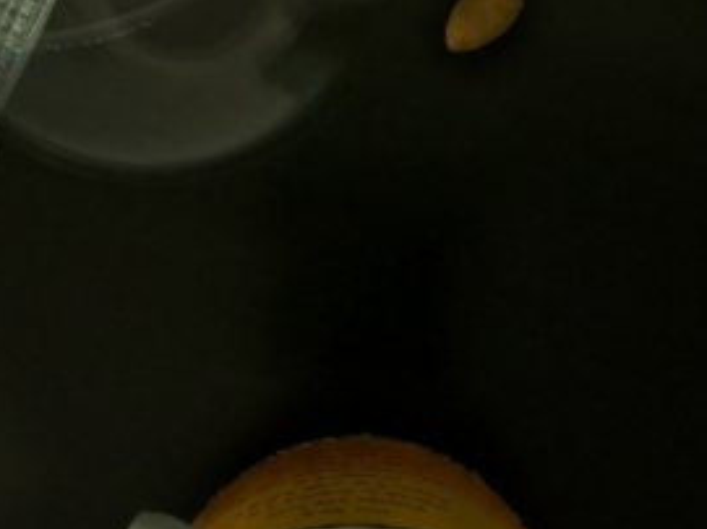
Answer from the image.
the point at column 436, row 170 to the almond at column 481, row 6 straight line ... 3.6 cm
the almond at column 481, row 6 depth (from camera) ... 20.0 cm
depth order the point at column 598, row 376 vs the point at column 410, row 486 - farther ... the point at column 598, row 376
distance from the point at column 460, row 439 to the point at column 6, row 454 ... 9.8 cm
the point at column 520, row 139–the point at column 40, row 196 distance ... 10.4 cm
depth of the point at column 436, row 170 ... 21.1 cm
